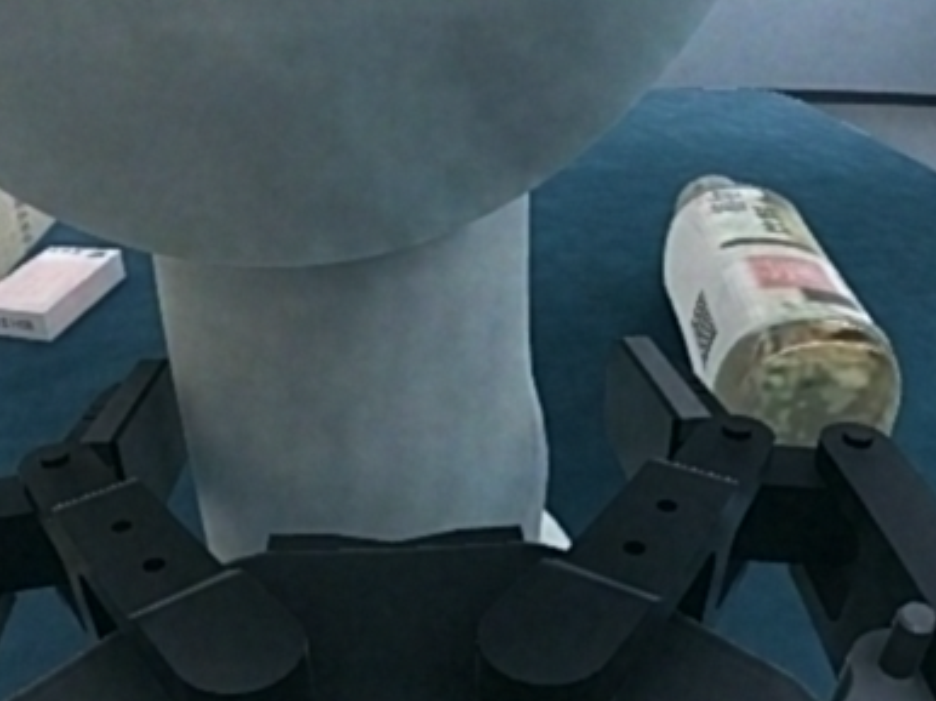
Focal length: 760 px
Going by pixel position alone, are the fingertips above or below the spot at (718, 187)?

below

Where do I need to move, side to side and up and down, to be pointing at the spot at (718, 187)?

right 14.1 centimeters, up 1.3 centimeters

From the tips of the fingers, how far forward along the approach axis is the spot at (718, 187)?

16.3 centimeters

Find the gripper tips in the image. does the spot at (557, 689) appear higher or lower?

lower

